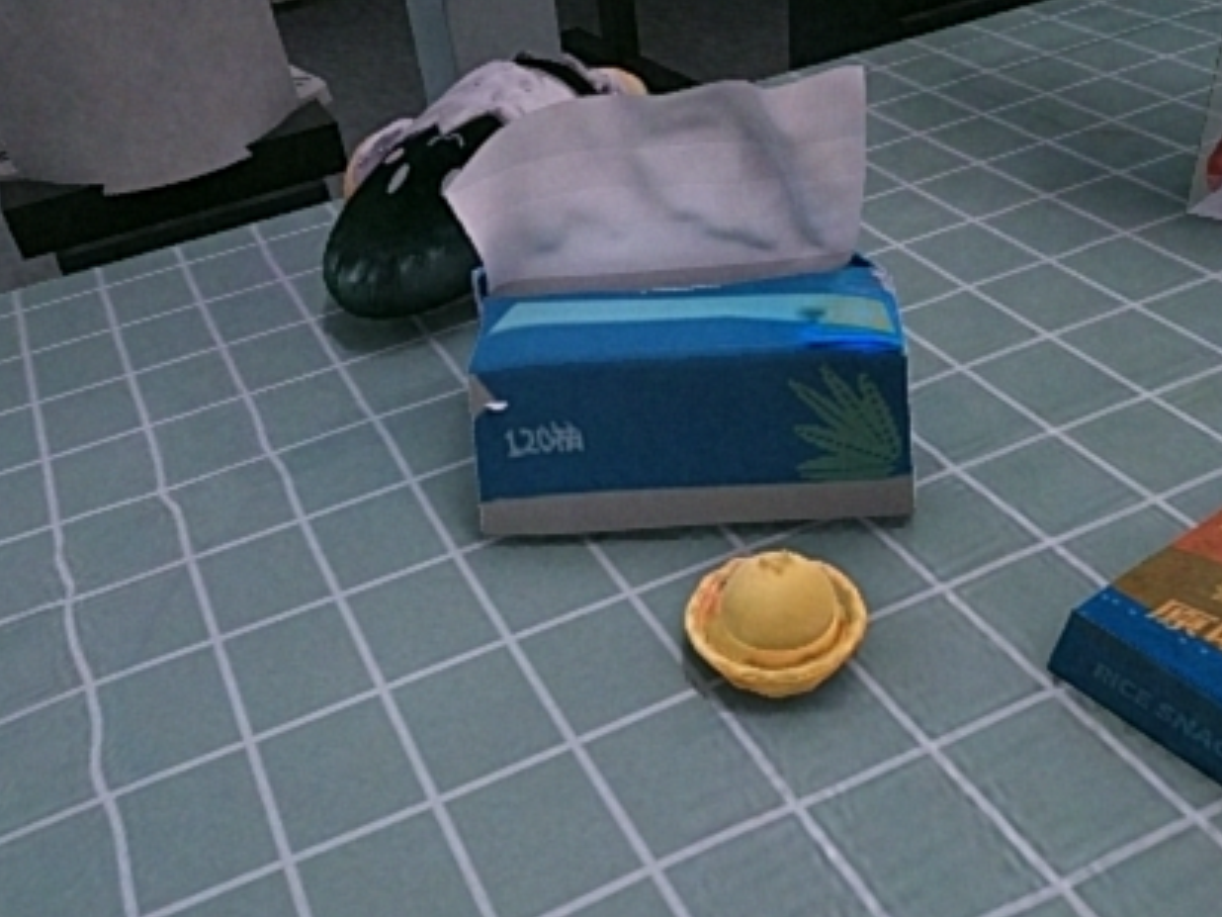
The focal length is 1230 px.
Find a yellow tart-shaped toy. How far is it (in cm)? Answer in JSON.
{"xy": [781, 627], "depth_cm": 31.4}
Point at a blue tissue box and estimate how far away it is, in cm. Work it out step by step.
Position in the image: (585, 396)
Endpoints: (471, 402), (910, 385)
Span in pixels = sqrt((910 - 471)**2 + (402 - 385)**2) = 439 px
Real span ~ 12.6 cm
Distance from the camera = focal length * real span / span in pixels = 1230 * 12.6 / 439 = 35.3 cm
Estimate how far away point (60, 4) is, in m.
0.571
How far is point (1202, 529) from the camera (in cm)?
32.2
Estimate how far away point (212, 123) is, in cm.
61.7
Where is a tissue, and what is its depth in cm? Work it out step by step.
Position in the image: (556, 194)
Endpoints: (456, 213), (865, 166)
Span in pixels = sqrt((865 - 456)**2 + (213 - 166)**2) = 412 px
Real span ~ 11.5 cm
Distance from the camera = focal length * real span / span in pixels = 1230 * 11.5 / 412 = 34.3 cm
